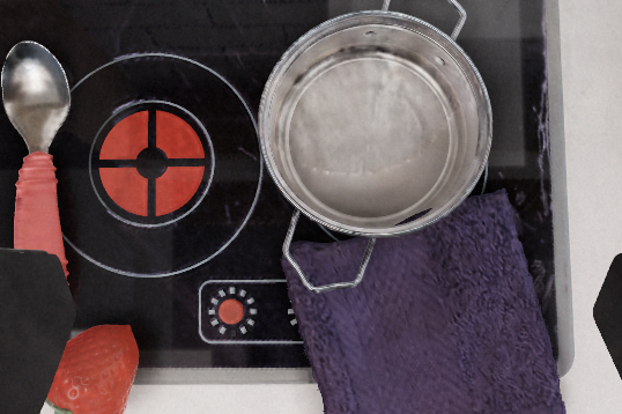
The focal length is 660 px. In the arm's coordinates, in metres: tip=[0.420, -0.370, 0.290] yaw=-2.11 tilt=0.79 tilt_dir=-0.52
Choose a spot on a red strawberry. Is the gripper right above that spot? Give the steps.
Red strawberry: at (108, 375)
Spot straight below the gripper: (323, 294)
Error right in the image ≈ -0.089 m
Error up in the image ≈ -0.034 m
Image right, in the arm's axes = (cos(yaw), sin(yaw)) = (cos(-2.11), sin(-2.11)) = (-0.513, -0.858)
Image up, in the arm's axes = (-sin(yaw), cos(yaw)) = (0.858, -0.513)
Move = error right × image right + error up × image up = -0.089 × (-0.513, -0.858) + (-0.034) × (0.858, -0.513) = (0.016, 0.094) m
Target = tip + move = (0.420, -0.370) + (0.016, 0.094) = (0.436, -0.276) m
Length of the move = √(0.016² + 0.094²) = 0.095 m
Lined up (within 0.02 m)? 0.095 ≥ 0.02, so no
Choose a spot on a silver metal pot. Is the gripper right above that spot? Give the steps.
Silver metal pot: at (417, 106)
Spot straight below the gripper: (323, 294)
Error right in the image ≈ 0.045 m
Error up in the image ≈ 0.088 m
Image right, in the arm's axes = (cos(yaw), sin(yaw)) = (cos(-2.11), sin(-2.11)) = (-0.513, -0.858)
Image up, in the arm's axes = (-sin(yaw), cos(yaw)) = (0.858, -0.513)
Move = error right × image right + error up × image up = 0.045 × (-0.513, -0.858) + 0.088 × (0.858, -0.513) = (0.052, -0.084) m
Target = tip + move = (0.420, -0.370) + (0.052, -0.084) = (0.472, -0.454) m
Length of the move = √(0.052² + (-0.084)²) = 0.099 m
Lined up (within 0.02 m)? 0.099 ≥ 0.02, so no
